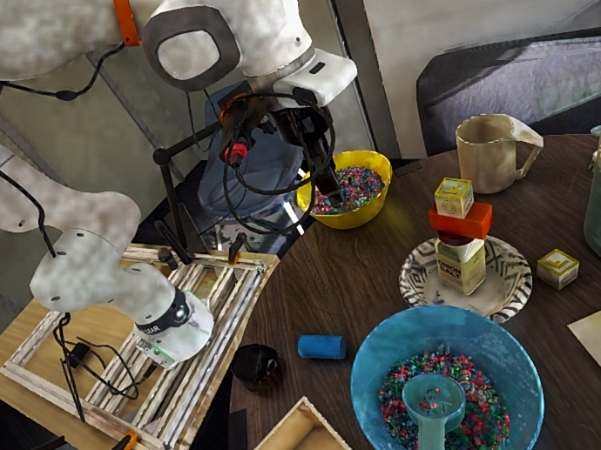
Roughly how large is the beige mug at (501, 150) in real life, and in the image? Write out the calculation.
True size ≈ 11.6 cm
Endpoints: (496, 113), (506, 188)
Size in pixels = √((506 - 496)² + (188 - 113)²) = 76 px
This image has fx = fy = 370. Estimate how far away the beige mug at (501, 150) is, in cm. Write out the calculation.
Depth = focal length · true size / size in pixels = 370 · 11.6 / 76 = 56.5 cm
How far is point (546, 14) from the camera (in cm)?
150.1
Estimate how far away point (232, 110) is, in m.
0.493
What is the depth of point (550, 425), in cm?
36.4
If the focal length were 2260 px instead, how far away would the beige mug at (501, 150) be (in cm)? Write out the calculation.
Depth = focal length · true size / size in pixels = 2260 · 11.6 / 76 = 344.9 cm
